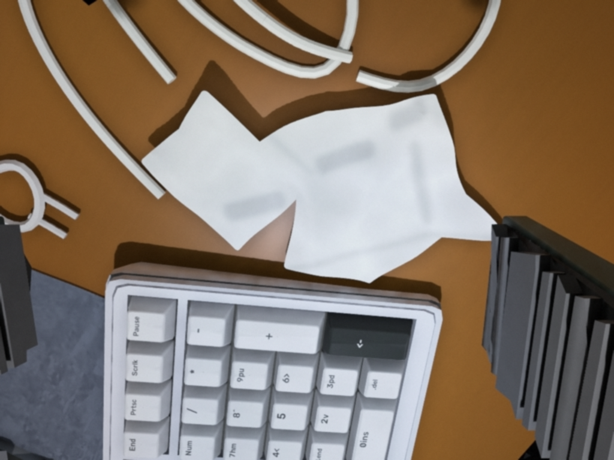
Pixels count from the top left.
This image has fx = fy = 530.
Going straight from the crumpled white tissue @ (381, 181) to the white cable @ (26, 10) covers 0.159 m.
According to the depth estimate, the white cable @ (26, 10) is 0.210 m from the camera.
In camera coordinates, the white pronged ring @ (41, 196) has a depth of 0.231 m.
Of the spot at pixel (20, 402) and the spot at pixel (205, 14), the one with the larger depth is the spot at pixel (20, 402).
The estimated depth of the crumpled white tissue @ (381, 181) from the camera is 0.230 m.
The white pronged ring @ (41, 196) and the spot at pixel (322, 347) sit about 0.140 m from each other.
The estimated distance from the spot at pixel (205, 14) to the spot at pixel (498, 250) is 0.169 m.
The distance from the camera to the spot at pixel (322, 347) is 0.233 m.
